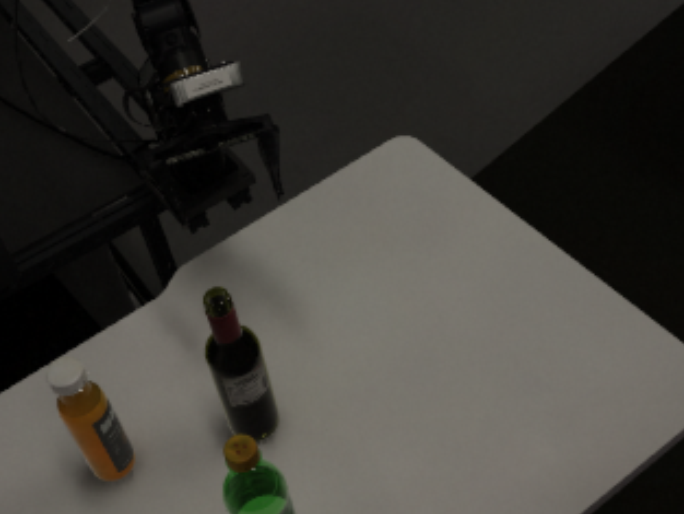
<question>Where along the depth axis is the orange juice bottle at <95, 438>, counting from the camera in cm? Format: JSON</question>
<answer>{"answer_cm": 106.1}</answer>
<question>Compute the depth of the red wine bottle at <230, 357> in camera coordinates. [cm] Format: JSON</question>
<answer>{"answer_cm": 103.1}</answer>
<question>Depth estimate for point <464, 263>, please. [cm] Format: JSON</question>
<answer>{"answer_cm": 130.0}</answer>
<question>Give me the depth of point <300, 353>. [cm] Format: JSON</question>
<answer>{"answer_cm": 123.0}</answer>
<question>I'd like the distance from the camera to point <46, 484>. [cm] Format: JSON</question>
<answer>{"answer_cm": 114.1}</answer>
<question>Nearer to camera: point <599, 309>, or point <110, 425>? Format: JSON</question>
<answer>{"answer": "point <110, 425>"}</answer>
